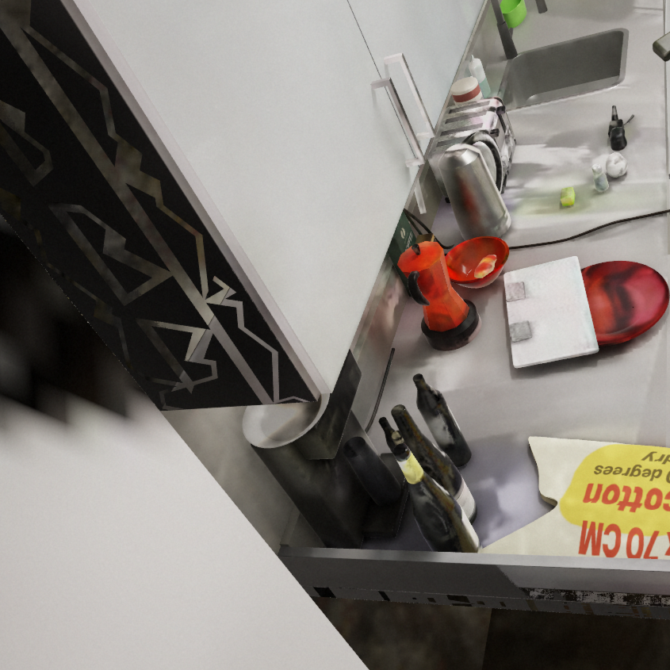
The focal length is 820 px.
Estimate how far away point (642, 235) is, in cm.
184.4
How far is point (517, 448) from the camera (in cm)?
152.6
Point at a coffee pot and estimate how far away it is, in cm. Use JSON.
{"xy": [417, 262], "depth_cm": 170.8}
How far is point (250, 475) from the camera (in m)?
1.390
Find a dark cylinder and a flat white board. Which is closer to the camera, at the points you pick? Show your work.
Dark cylinder: at (366, 460), depth ≈ 143.8 cm
Flat white board: at (537, 292), depth ≈ 179.2 cm
Comparison: 143.8 < 179.2
Closer: dark cylinder
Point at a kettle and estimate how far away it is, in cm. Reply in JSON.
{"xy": [465, 193], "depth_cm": 197.6}
